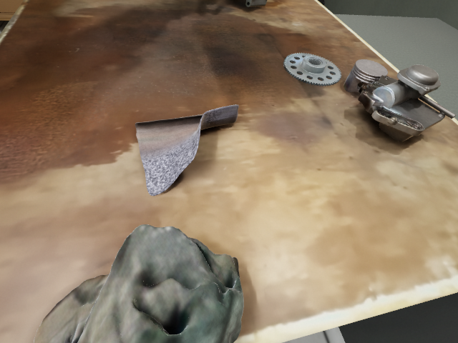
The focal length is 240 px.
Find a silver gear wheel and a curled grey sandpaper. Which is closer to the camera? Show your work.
Silver gear wheel: at (316, 71), depth ≈ 41.7 cm
Curled grey sandpaper: at (177, 143), depth ≈ 28.0 cm
Depths: 28.0 < 41.7
Closer to the camera: curled grey sandpaper
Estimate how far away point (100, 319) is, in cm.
13.7
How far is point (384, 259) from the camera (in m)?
0.228
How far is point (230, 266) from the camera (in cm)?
17.4
